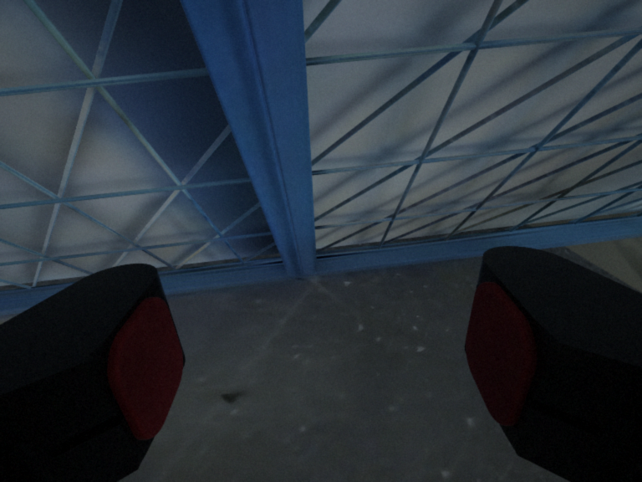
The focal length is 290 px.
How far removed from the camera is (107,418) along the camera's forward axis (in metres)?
0.067

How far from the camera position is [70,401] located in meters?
0.062

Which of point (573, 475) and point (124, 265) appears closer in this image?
point (573, 475)

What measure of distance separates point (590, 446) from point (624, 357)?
2.4cm

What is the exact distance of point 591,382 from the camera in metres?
0.059

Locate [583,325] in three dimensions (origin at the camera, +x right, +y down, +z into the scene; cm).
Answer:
(5.7, 1.8, 6.4)

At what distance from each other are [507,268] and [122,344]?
0.106 m

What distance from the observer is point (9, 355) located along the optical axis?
0.209ft

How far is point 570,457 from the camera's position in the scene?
0.220 ft

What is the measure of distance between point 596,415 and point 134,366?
105mm

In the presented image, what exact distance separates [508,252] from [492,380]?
0.041 meters

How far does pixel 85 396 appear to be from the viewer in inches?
2.48

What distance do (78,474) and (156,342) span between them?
31mm

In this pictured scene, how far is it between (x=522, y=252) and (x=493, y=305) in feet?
0.091

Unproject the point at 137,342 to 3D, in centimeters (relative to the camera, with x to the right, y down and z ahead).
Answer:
(-4.7, 2.6, 7.5)

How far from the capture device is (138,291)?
0.085 m

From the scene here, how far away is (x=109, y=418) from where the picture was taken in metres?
0.068

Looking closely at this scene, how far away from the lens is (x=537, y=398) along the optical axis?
0.066m

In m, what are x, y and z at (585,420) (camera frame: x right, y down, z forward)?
(0.059, 0.040, 0.065)

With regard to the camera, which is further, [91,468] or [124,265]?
[124,265]
